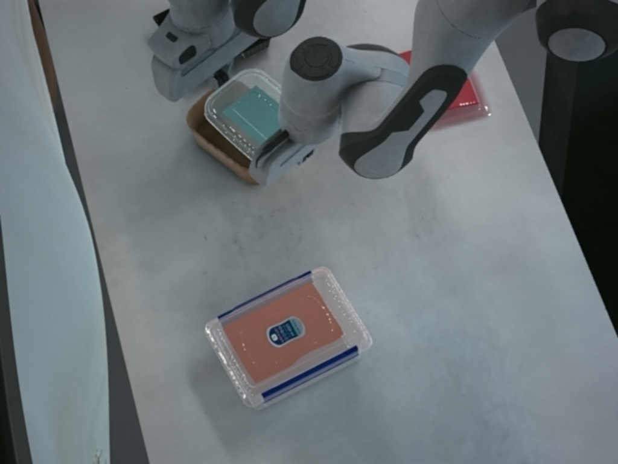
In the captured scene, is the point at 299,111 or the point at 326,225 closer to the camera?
the point at 299,111

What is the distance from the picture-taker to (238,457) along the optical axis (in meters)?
2.38

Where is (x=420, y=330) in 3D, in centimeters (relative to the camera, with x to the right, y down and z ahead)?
(16.5, 14.5, 246.4)

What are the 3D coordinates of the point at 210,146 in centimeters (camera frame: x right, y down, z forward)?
(-15.3, -13.3, 260.5)

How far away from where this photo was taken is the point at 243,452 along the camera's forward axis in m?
2.39

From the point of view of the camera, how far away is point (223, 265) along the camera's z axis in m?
2.54

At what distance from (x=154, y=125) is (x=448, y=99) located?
676 millimetres

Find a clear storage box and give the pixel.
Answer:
(288, 392)

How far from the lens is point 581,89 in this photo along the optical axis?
9.171ft

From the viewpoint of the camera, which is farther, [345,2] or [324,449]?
[345,2]

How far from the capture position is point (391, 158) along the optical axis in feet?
7.38

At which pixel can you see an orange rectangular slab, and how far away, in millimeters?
(333,327), 2395 millimeters

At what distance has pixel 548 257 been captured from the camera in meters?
2.51

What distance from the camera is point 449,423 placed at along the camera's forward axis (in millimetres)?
2387

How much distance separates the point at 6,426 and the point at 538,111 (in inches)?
95.87

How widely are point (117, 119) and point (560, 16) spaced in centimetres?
95.1

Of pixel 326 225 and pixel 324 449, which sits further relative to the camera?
pixel 326 225

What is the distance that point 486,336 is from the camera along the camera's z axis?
2452 millimetres

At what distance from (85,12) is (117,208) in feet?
1.28
